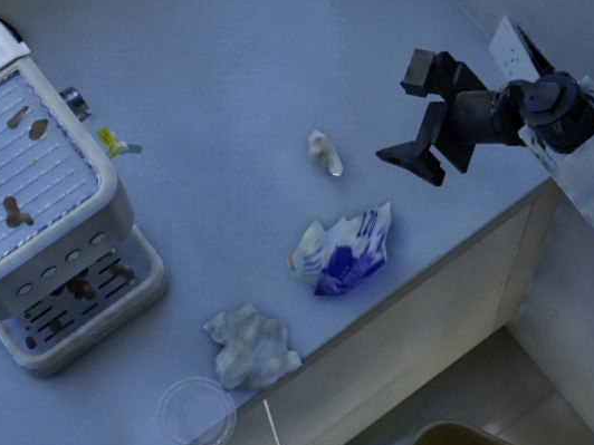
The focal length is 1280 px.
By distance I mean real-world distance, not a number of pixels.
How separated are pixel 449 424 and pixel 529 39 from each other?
0.66m

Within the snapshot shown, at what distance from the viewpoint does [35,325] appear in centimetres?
140.5

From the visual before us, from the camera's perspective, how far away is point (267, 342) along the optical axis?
4.638ft

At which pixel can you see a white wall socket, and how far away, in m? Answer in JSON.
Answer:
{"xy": [516, 55], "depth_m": 1.466}

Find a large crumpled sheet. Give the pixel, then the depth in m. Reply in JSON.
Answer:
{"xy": [265, 339], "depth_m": 1.415}

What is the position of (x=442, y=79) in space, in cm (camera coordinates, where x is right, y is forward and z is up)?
(15.1, 132.1, 14.8)

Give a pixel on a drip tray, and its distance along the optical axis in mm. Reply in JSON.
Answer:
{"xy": [30, 342], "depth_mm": 1396}

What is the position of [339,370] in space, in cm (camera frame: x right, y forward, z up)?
(5.6, 165.5, -19.2)

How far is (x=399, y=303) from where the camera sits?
5.157 feet

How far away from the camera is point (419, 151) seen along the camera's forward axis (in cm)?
135.1

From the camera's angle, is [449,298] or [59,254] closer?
[59,254]

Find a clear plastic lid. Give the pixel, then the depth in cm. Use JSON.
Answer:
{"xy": [199, 405], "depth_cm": 139.5}

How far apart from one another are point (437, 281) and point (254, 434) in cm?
30.4

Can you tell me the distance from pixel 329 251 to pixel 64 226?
35.1 cm

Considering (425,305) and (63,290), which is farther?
(425,305)

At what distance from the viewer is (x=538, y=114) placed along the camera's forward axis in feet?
4.18

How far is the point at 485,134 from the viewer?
133.6 cm

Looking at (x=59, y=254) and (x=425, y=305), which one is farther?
(x=425, y=305)

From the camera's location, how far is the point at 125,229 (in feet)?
4.15

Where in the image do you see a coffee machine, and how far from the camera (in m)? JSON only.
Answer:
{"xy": [12, 224], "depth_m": 1.185}

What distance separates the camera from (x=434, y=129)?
1352mm

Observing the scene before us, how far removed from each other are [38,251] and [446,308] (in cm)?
73.9

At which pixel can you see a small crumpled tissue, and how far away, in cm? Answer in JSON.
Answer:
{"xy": [326, 156], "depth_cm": 148.2}
